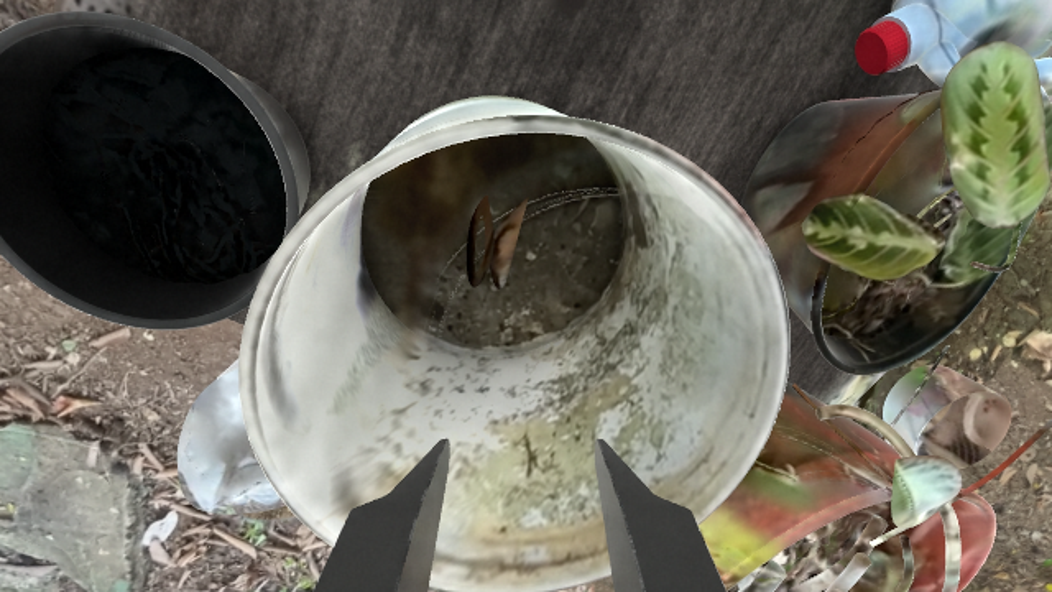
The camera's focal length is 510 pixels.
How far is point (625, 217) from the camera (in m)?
0.346
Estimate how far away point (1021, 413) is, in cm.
144.1
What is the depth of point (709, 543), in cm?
29.1
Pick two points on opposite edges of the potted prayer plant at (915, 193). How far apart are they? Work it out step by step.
True span ≈ 15.0 cm
Opposite edges: (871, 97), (971, 312)
Span in the image = √((971 - 871)² + (312 - 97)²) = 237 px
